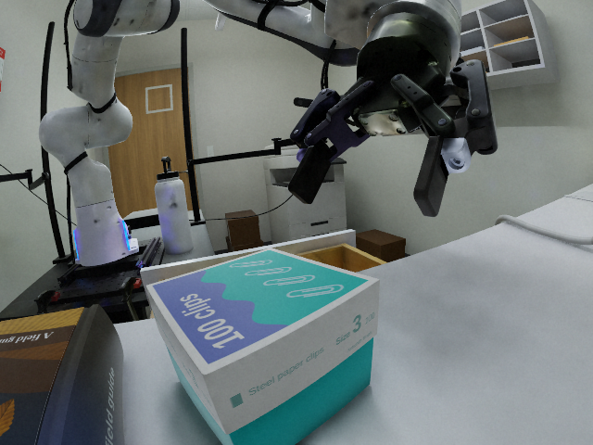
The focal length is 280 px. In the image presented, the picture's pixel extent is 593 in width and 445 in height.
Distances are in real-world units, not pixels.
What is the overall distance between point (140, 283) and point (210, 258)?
0.185 metres

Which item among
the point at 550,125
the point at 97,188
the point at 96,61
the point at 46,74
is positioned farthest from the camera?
the point at 550,125

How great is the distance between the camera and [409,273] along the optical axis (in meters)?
0.228

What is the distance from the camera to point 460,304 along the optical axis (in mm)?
166

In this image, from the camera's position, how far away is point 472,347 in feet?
0.399

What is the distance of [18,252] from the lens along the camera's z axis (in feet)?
2.911

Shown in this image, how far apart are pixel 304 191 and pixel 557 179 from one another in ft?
5.359

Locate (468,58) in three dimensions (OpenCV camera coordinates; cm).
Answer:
(96.8, -92.1, 115.1)

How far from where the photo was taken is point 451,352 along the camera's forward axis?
4.80 inches

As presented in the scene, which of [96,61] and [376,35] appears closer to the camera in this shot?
[376,35]

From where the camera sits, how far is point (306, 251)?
54.9 centimetres

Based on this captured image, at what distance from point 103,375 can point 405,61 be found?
0.836 feet

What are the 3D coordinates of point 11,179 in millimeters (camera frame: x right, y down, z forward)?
(-1114, -168, 655)

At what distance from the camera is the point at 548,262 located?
0.630ft

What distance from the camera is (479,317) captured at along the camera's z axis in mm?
146

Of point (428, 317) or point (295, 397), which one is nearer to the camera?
point (295, 397)

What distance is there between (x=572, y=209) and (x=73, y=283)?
1138 millimetres
